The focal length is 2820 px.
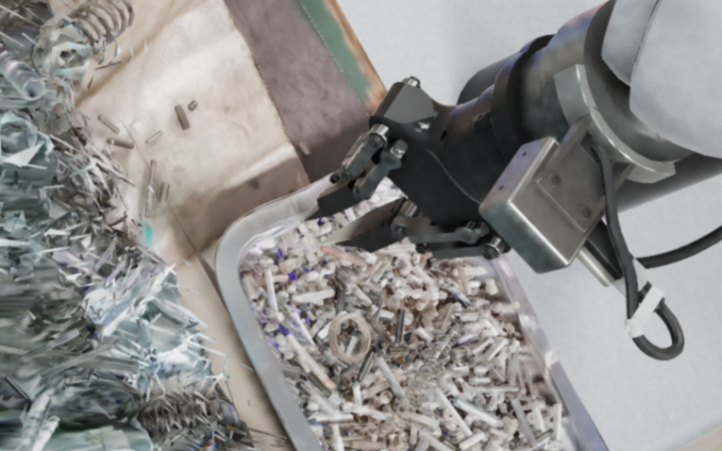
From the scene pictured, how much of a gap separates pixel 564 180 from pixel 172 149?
30.9 cm

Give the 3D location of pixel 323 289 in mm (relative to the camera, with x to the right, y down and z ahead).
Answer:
(-19, 32, 1418)

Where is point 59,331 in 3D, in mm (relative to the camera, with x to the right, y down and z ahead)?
(-140, 49, 1313)

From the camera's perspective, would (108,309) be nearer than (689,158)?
Yes

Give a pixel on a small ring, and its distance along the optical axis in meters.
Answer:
(360,319), 1.421 meters

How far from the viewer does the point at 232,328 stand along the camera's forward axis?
1418mm

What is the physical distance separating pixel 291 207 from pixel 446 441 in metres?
0.150

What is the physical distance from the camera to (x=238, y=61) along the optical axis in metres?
1.455

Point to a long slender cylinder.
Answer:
(319, 375)

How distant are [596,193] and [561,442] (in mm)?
349

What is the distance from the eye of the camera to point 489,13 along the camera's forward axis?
1991 mm

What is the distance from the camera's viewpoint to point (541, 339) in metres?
1.498

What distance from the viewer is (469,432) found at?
4.743 feet

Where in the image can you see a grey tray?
(292, 417)

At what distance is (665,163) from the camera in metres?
1.194

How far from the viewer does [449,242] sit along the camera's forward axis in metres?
1.332

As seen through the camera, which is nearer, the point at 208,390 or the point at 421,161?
the point at 421,161

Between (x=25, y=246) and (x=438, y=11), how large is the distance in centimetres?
70.9

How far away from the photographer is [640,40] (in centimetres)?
114.6

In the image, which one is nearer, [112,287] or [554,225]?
[554,225]
